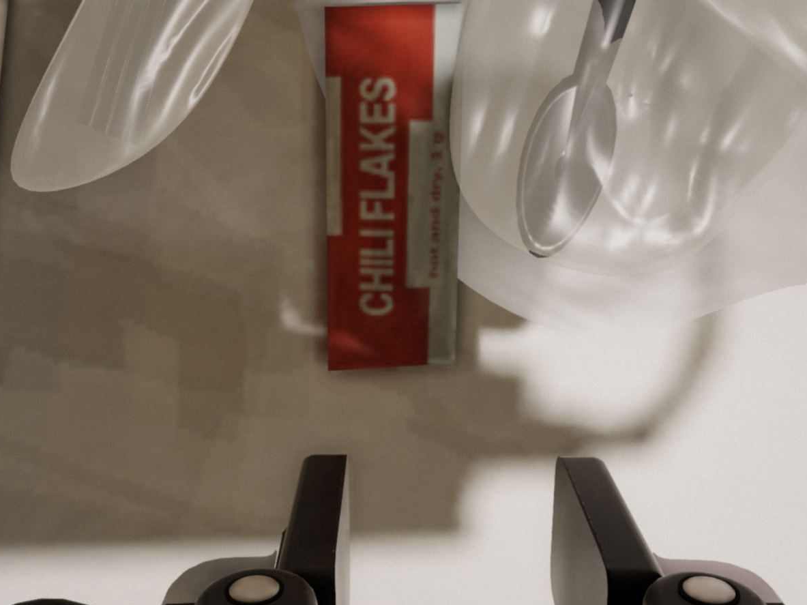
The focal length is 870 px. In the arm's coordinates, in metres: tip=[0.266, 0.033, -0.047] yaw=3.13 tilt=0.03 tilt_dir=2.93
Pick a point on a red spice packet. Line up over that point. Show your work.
Red spice packet: pixel (365, 161)
Going straight down, the gripper lands at: (433, 422)
Error right in the image: about -0.013 m
Error up in the image: about 0.051 m
Image right, in the arm's axes = (cos(yaw), sin(yaw)) = (cos(3.13), sin(3.13)) = (-1.000, 0.012)
Image up, in the arm's axes = (-sin(yaw), cos(yaw)) = (-0.012, -1.000)
Move = error right * image right + error up * image up = -0.013 * (-1.000, 0.012) + 0.051 * (-0.012, -1.000) = (0.012, -0.051) m
Goal = tip + move = (0.266, 0.033) + (0.012, -0.051) = (0.278, -0.018) m
Length of the move = sqrt(0.012^2 + (-0.051)^2) = 0.052 m
Lined up before moving (within 0.02 m)? 0.052 >= 0.02, so no
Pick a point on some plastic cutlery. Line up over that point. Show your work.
Plastic cutlery: pixel (129, 101)
Going straight down, the gripper lands at: (433, 422)
Error right in the image: about -0.053 m
Error up in the image: about 0.061 m
Image right, in the arm's axes = (cos(yaw), sin(yaw)) = (cos(3.13), sin(3.13)) = (-1.000, 0.012)
Image up, in the arm's axes = (-sin(yaw), cos(yaw)) = (-0.012, -1.000)
Move = error right * image right + error up * image up = -0.053 * (-1.000, 0.012) + 0.061 * (-0.012, -1.000) = (0.052, -0.062) m
Goal = tip + move = (0.266, 0.033) + (0.052, -0.062) = (0.318, -0.029) m
Length of the move = sqrt(0.052^2 + (-0.062)^2) = 0.081 m
Lined up before moving (within 0.02 m)? 0.081 >= 0.02, so no
